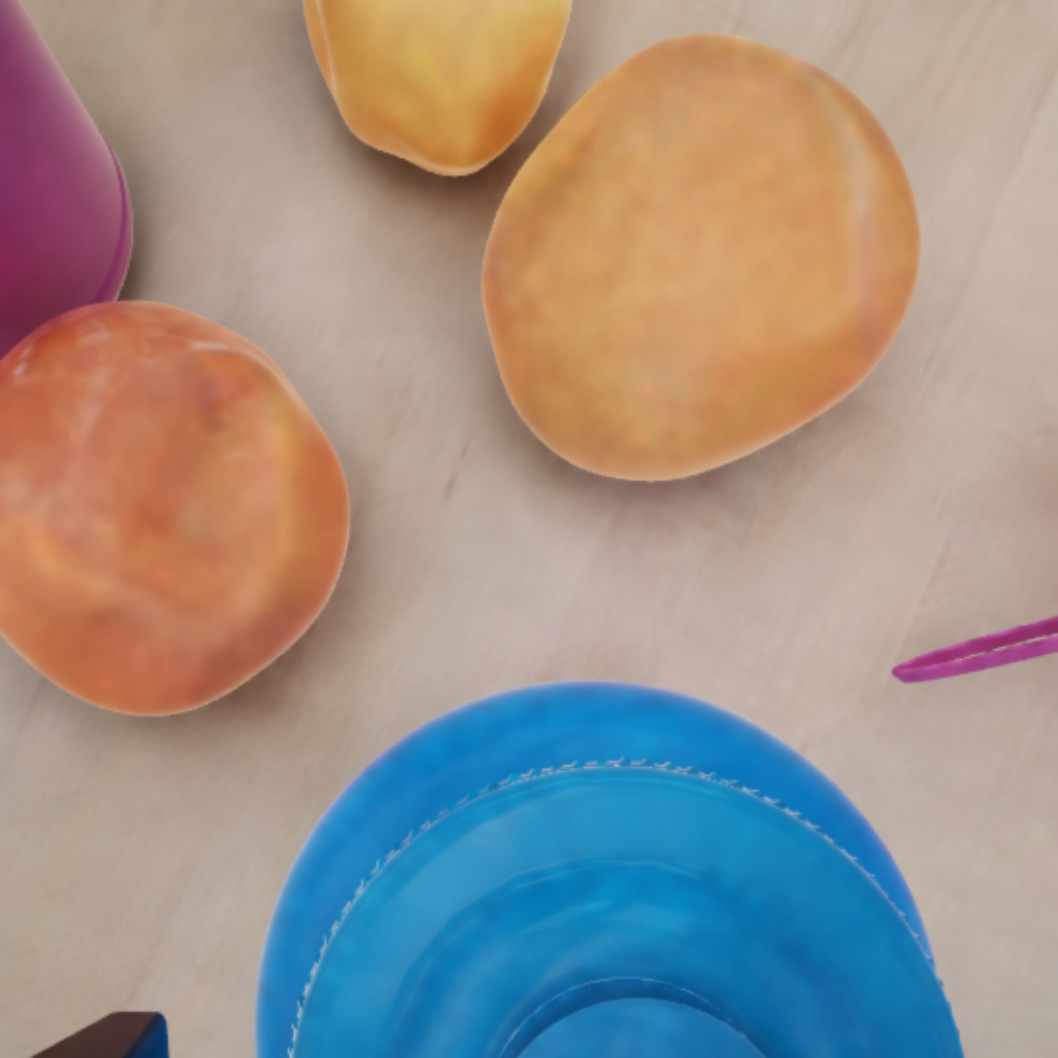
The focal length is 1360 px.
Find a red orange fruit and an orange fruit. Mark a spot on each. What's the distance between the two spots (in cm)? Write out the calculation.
Red orange fruit: pixel (145, 485), depth ~ 22.1 cm
Orange fruit: pixel (755, 309), depth ~ 21.9 cm
Gap in the image plane ~ 10.3 cm
Depth gap = 22.1 - 21.9 = 0.2 cm
Total distance = sqrt(gap in the image plane**2 + depth gap**2) = sqrt(10.3**2 + 0.2**2) = 10.3 cm
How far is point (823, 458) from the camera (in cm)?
28.0
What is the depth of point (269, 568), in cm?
22.9
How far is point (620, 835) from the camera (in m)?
0.092
